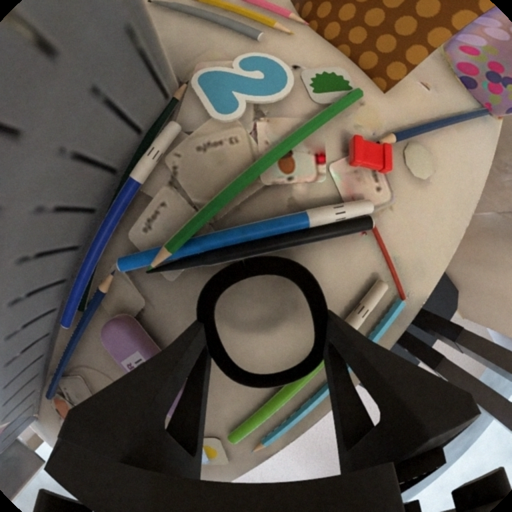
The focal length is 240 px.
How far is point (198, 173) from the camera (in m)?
0.125
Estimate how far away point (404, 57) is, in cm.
9.1
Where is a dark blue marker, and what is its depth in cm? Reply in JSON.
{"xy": [89, 261], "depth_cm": 12.1}
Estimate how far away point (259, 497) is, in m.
0.025
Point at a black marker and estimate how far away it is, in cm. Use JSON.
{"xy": [277, 240], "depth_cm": 12.4}
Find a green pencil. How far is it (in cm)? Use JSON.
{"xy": [210, 206], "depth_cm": 11.7}
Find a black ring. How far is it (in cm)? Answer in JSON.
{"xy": [308, 365], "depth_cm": 10.5}
